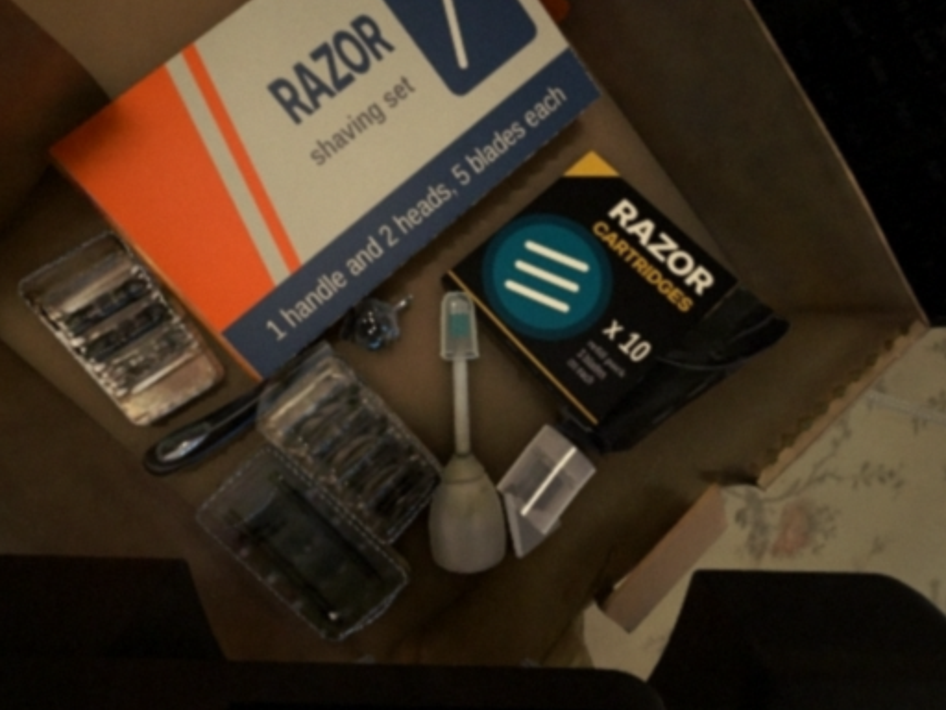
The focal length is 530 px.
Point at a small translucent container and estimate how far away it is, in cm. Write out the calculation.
Pixel: (547, 481)
Edges: (509, 529), (574, 445)
Size in pixels = sqrt((574 - 509)^2 + (529 - 445)^2) = 106 px
Physical size ≈ 4.8 cm
Distance from the camera = focal length * physical size / size in pixels = 530 * 4.8 / 106 = 24.0 cm
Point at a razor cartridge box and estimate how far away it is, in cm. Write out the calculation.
Pixel: (640, 355)
Edges: (530, 203), (695, 399)
Size in pixels = sqrt((695 - 530)^2 + (399 - 203)^2) = 256 px
Physical size ≈ 11.2 cm
Distance from the camera = focal length * physical size / size in pixels = 530 * 11.2 / 256 = 23.2 cm
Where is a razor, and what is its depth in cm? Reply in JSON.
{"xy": [180, 457], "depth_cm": 21.4}
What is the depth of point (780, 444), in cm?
20.4
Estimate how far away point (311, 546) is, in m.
0.23
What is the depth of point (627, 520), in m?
0.23
